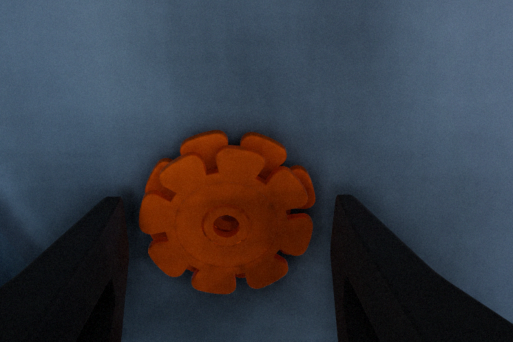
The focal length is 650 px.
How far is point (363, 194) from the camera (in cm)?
12.3
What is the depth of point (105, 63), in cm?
11.0
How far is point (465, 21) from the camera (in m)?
0.108
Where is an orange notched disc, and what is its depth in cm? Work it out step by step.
Position in the image: (264, 219)
Opposite edges: (148, 234), (304, 205)
Apparent size = sqrt((304 - 148)^2 + (234 - 205)^2) = 159 px
Physical size: about 3.0 cm
Depth = focal length * physical size / apparent size = 650 * 3.0 / 159 = 12.3 cm
